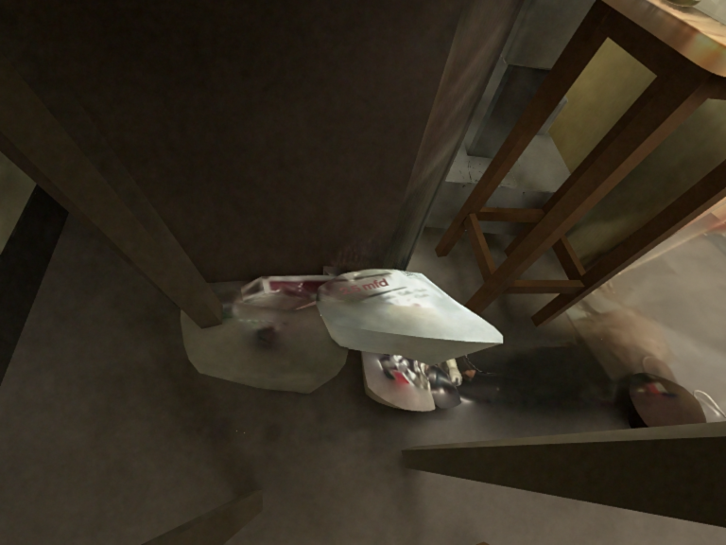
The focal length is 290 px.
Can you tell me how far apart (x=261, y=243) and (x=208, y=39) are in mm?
259

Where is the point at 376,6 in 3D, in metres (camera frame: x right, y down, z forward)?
(0.010, -0.198, 0.213)

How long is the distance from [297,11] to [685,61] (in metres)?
0.426

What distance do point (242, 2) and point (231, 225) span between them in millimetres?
251

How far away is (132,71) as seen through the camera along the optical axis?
23.0 cm

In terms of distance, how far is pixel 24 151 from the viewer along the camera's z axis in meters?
0.194

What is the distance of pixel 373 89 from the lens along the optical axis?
26.3cm

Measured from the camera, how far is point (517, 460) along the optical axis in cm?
25.3

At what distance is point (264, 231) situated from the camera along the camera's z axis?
41.4cm

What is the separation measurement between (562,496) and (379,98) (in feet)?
1.171

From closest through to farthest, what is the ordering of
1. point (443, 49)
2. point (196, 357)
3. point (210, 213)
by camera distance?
point (443, 49) < point (210, 213) < point (196, 357)

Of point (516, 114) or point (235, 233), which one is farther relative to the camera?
point (516, 114)

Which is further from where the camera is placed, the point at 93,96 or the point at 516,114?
the point at 516,114

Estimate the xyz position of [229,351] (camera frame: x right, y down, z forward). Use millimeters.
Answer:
(-212, 125, 453)

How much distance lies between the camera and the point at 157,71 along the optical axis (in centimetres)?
23.2

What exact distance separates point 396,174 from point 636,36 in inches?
14.31

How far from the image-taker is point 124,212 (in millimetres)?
252

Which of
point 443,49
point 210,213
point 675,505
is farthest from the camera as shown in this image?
point 210,213

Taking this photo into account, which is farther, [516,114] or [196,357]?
[516,114]

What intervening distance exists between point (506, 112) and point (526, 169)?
18.4 cm

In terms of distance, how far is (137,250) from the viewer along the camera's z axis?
29.3 cm

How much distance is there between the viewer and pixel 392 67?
0.816 ft

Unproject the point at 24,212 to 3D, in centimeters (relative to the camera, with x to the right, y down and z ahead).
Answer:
(-88.6, -15.7, 74.8)
